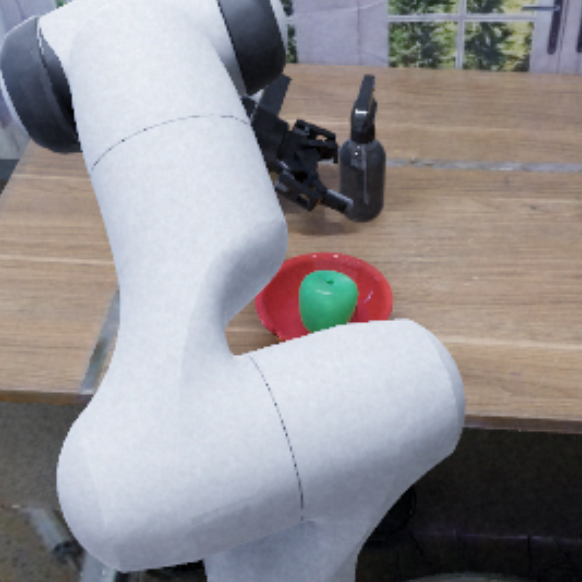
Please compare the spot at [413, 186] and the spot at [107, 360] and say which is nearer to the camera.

The spot at [107, 360]

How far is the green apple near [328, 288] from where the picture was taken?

Approx. 40.6 in

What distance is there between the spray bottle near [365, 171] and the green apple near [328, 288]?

Approx. 8.4 in

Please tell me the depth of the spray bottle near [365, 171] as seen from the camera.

Approx. 46.2 in

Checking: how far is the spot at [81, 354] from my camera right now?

Approx. 42.7 in

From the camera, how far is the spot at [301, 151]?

Approx. 47.1 in

